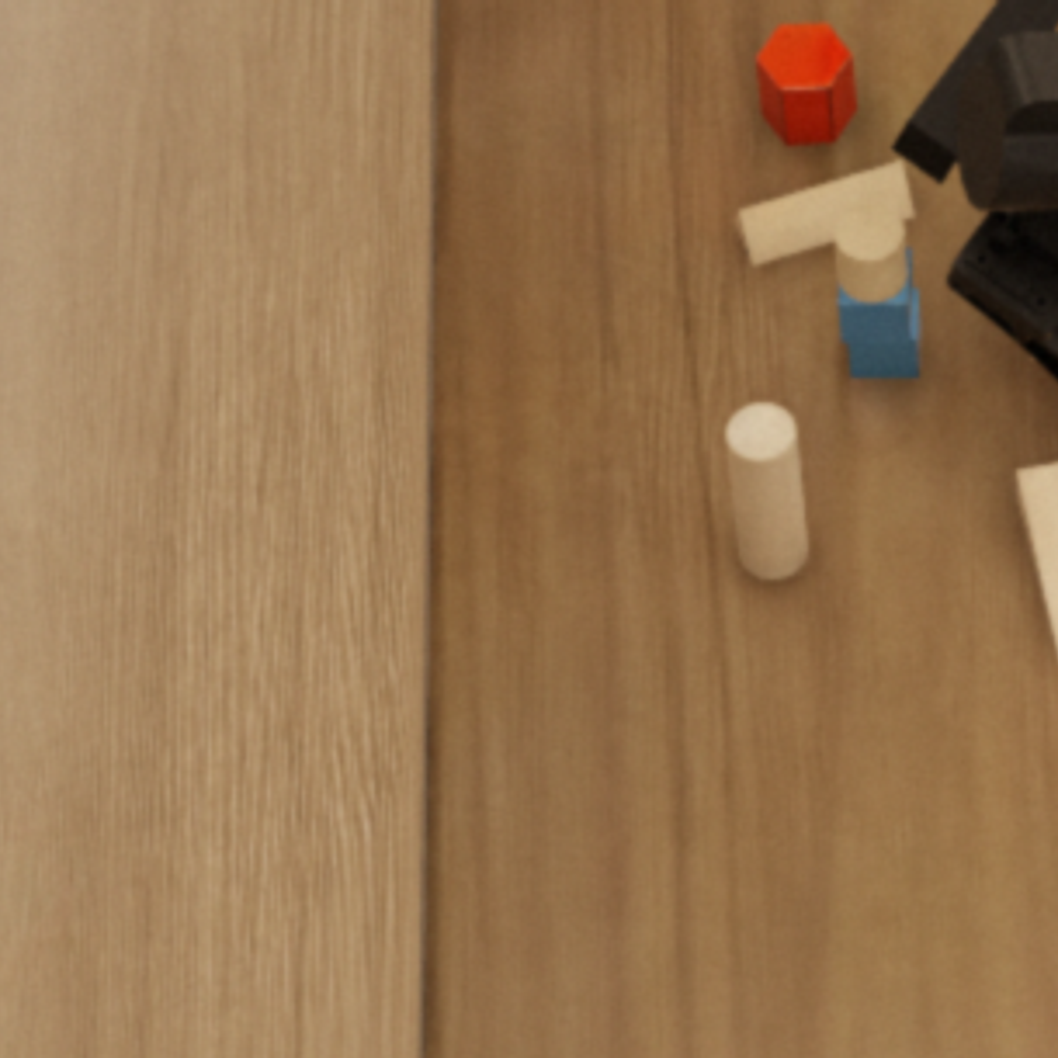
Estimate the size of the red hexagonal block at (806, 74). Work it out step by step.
True size ≈ 5.3 cm
Edge pixels: (806, 25), (806, 144)
Apparent size = 144 - 25 = 119 px
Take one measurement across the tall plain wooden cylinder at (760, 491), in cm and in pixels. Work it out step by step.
True size ≈ 2.8 cm
Edge pixels: (732, 494), (800, 487)
Apparent size = √((800 - 732)² + (494 - 487)²) = 68 px
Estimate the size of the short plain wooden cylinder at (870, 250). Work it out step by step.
True size ≈ 4.1 cm
Edge pixels: (866, 204), (875, 301)
Apparent size = √((875 - 866)² + (301 - 204)²) = 97 px
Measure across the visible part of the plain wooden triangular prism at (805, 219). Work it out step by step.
True size ≈ 7.7 cm
Edge pixels: (742, 239), (908, 188)
Apparent size = √((908 - 742)² + (239 - 188)²) = 174 px
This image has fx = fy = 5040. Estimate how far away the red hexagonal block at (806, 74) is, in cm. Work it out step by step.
Distance = focal length · true size / apparent size = 5040 · 5.3 / 119 = 224.5 cm
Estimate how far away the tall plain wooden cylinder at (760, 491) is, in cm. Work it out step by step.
Distance = focal length · true size / apparent size = 5040 · 2.8 / 68 = 207.5 cm
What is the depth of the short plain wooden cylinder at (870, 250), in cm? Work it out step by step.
Distance = focal length · true size / apparent size = 5040 · 4.1 / 97 = 213.0 cm
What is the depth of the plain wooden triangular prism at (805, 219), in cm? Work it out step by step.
Distance = focal length · true size / apparent size = 5040 · 7.7 / 174 = 223.0 cm
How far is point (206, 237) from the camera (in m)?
2.083
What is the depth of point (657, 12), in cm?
229.7
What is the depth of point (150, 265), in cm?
207.7
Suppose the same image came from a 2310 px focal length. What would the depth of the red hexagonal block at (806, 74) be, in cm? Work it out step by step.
Distance = focal length · true size / apparent size = 2310 · 5.3 / 119 = 102.9 cm
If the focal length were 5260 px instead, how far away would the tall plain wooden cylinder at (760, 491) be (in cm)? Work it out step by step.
Distance = focal length · true size / apparent size = 5260 · 2.8 / 68 = 216.6 cm
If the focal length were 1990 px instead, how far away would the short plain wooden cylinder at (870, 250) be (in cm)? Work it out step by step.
Distance = focal length · true size / apparent size = 1990 · 4.1 / 97 = 84.1 cm
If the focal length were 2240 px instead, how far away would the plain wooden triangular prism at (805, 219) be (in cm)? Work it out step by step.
Distance = focal length · true size / apparent size = 2240 · 7.7 / 174 = 99.1 cm
